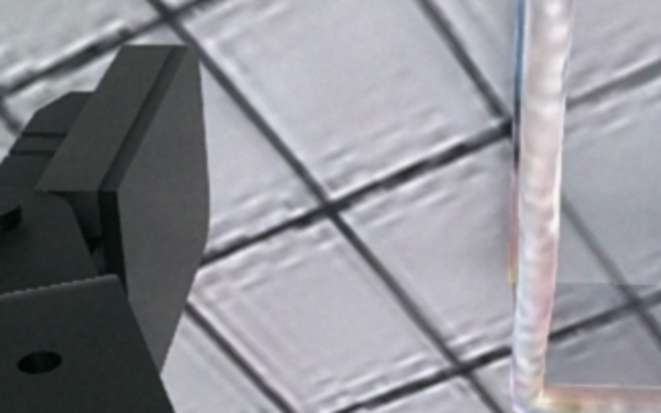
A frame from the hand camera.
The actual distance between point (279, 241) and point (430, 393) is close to forty-nine millimetres.
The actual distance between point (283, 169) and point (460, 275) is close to forty millimetres.
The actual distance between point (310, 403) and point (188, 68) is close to one hundred seventy-seven millimetres.
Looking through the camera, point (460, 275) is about two hundred ninety-five millimetres away.
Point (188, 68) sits one hundred fifty-four millimetres from the camera.
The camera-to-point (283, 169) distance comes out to two hundred eighty-three millimetres.
